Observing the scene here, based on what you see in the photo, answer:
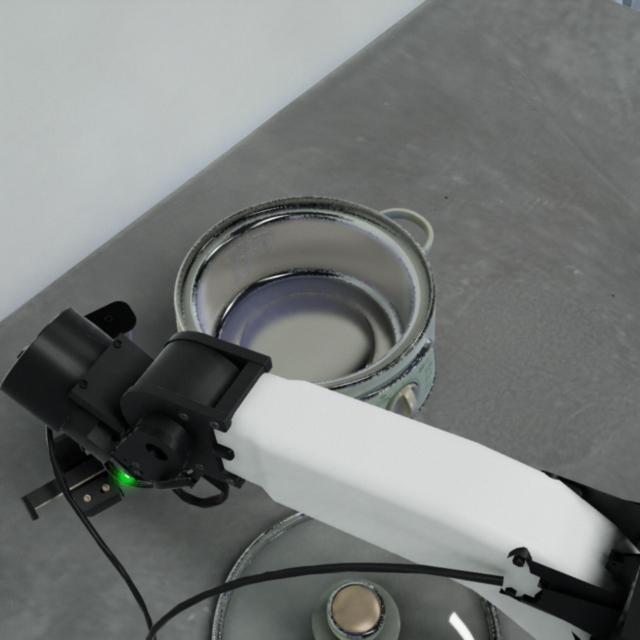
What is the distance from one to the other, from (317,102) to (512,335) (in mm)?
464

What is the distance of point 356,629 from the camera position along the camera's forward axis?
0.637m

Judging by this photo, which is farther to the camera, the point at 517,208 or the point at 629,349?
the point at 517,208

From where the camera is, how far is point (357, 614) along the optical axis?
0.643m

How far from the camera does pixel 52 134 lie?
2.798 feet

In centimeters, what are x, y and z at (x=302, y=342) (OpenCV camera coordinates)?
(-1.7, 2.2, 82.8)

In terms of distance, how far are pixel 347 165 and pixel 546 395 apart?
407mm

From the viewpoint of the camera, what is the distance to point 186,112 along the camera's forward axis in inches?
39.42

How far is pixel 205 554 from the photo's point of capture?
29.24 inches

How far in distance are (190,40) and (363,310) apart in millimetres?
374

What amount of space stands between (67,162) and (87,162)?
0.094 feet

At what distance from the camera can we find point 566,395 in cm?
84.4

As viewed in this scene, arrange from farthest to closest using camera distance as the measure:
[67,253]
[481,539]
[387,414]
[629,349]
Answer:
1. [67,253]
2. [629,349]
3. [387,414]
4. [481,539]

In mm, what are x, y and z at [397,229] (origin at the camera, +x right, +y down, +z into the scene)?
(75, -88, 809)

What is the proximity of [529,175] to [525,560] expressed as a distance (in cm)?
78.6

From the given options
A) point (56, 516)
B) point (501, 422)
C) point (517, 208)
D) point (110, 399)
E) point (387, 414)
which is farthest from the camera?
point (517, 208)

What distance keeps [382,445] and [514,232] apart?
2.190 ft

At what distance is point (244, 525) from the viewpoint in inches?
29.91

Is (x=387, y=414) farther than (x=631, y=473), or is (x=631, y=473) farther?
(x=631, y=473)

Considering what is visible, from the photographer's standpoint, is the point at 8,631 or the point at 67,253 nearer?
the point at 8,631

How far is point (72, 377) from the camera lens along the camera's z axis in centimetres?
45.3

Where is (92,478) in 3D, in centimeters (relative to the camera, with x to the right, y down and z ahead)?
(-15.7, 10.9, 57.3)

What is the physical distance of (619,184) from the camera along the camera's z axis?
104.2 centimetres
